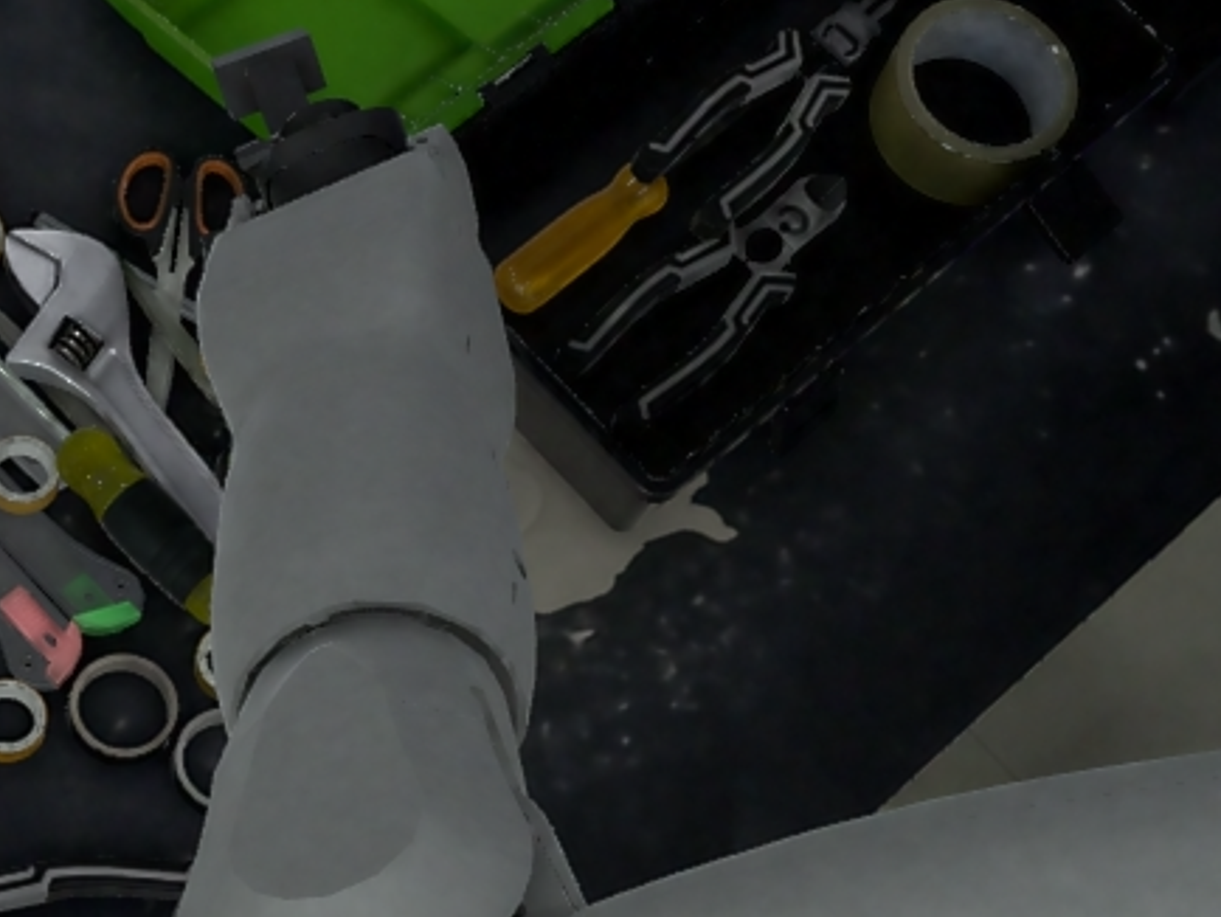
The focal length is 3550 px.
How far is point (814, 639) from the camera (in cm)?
168.6
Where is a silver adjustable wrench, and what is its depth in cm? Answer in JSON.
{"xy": [164, 457], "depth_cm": 164.9}
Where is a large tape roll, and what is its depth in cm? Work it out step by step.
Location: (1033, 57)
Endpoints: (919, 191), (1027, 11)
Apparent span = √((1027 − 919)² + (191 − 11)²) = 210 px
Real span ≈ 10.5 cm
Depth = focal length × real span ÷ apparent span = 3550 × 10.5 ÷ 210 = 177.5 cm
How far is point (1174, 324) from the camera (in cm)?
178.1
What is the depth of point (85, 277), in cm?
167.1
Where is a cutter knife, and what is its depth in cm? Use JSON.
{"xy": [74, 569], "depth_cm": 163.1}
